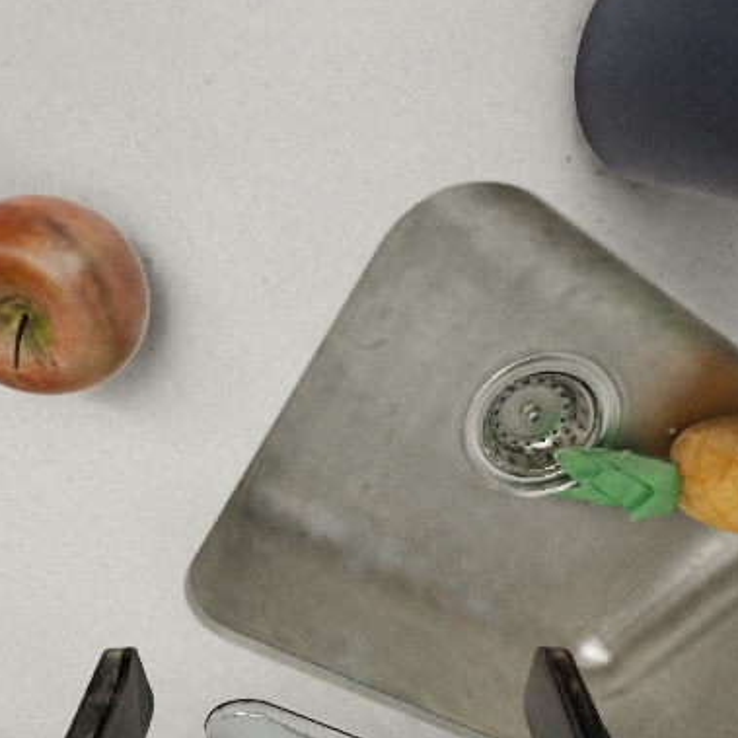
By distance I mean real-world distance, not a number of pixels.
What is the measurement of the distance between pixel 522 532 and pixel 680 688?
169mm

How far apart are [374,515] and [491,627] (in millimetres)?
148

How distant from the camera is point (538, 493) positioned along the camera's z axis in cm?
45.8

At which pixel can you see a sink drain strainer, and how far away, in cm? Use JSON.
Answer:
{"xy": [518, 427], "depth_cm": 46.8}

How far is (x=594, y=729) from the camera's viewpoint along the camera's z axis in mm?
98

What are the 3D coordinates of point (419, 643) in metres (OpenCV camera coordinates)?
(0.038, 0.213, 0.414)

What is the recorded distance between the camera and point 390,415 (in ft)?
1.410

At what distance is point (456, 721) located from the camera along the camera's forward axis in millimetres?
360

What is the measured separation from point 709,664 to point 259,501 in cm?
36.4

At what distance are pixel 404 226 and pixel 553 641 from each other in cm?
37.6

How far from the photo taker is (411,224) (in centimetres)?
38.7

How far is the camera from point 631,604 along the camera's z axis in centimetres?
49.0

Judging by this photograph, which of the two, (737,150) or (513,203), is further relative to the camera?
(513,203)

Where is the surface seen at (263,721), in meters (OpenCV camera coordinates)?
(-0.063, 0.215, 0.315)

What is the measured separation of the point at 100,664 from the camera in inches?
4.25

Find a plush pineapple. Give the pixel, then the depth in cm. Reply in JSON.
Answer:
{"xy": [729, 485], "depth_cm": 37.8}

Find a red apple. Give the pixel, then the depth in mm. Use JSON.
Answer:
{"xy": [30, 267], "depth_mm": 182}

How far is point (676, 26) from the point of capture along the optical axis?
15.5 centimetres
